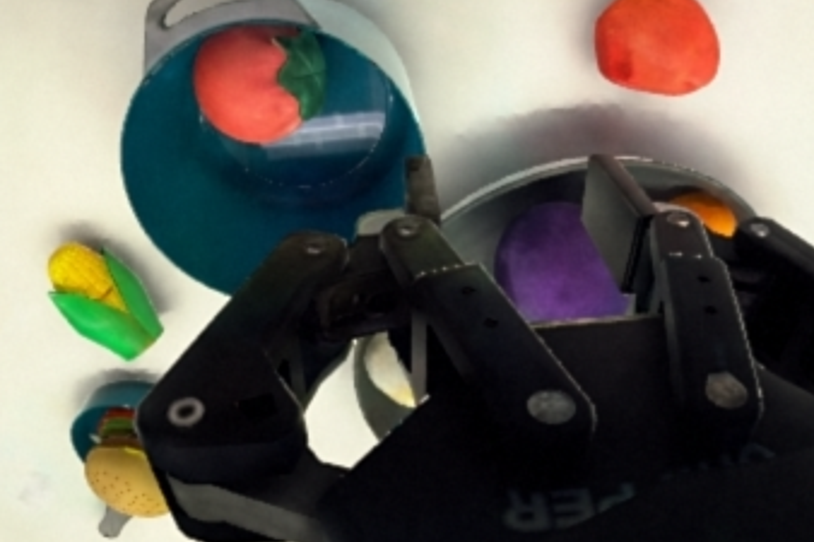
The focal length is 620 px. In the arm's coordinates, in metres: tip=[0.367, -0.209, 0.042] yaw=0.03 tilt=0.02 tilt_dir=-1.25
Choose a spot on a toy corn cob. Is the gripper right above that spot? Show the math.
Toy corn cob: at (126, 319)
Going straight down, the gripper lands at: (457, 62)
Gap right in the picture ≈ -0.176 m
Gap up in the picture ≈ -0.123 m
Picture right, in the arm's axes = (cos(yaw), sin(yaw)) = (cos(0.03), sin(0.03)) = (1.000, 0.030)
Picture up, in the arm's axes = (-sin(yaw), cos(yaw)) = (-0.030, 1.000)
Move = gap right × picture right + gap up × picture up = -0.176 × (1.000, 0.030) + (-0.123) × (-0.030, 1.000) = (-0.172, -0.128) m
Target = tip + move = (0.367, -0.209) + (-0.172, -0.128) = (0.195, -0.337) m
Distance to move = √((-0.172)² + (-0.128)²) = 0.214 m
Lined up (within 0.02 m)? 0.214 ≥ 0.02, so no
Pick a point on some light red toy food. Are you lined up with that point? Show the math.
Light red toy food: at (670, 37)
Going straight down, the gripper lands at: (457, 62)
Gap right in the picture ≈ 0.082 m
Gap up in the picture ≈ 0.025 m
Picture right, in the arm's axes = (cos(yaw), sin(yaw)) = (cos(0.03), sin(0.03)) = (1.000, 0.030)
Picture up, in the arm's axes = (-sin(yaw), cos(yaw)) = (-0.030, 1.000)
Move = gap right × picture right + gap up × picture up = 0.082 × (1.000, 0.030) + 0.025 × (-0.030, 1.000) = (0.081, 0.027) m
Target = tip + move = (0.367, -0.209) + (0.081, 0.027) = (0.448, -0.182) m
Distance to move = √(0.081² + 0.027²) = 0.085 m
Lined up (within 0.02 m)? 0.085 ≥ 0.02, so no
